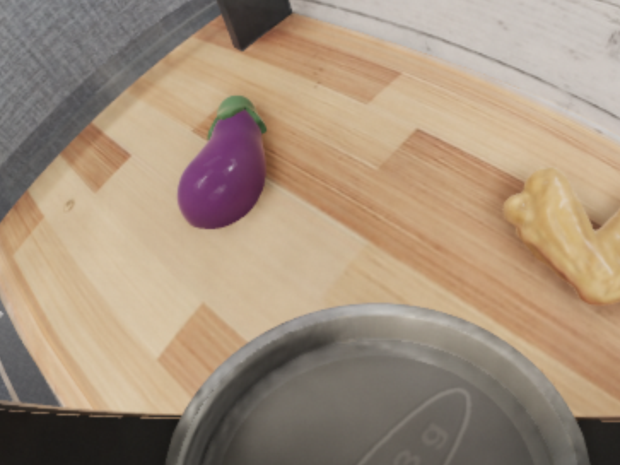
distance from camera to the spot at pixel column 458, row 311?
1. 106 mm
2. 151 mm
2
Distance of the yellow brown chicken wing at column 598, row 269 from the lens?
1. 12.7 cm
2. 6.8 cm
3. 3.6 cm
1
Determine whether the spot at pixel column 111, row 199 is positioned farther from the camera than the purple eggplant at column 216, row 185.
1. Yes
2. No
1
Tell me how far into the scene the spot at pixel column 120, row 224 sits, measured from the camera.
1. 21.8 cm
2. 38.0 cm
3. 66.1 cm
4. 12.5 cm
1
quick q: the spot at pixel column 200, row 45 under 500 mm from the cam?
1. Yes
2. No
1
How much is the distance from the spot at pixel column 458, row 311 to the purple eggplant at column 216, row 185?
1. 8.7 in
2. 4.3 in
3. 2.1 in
2
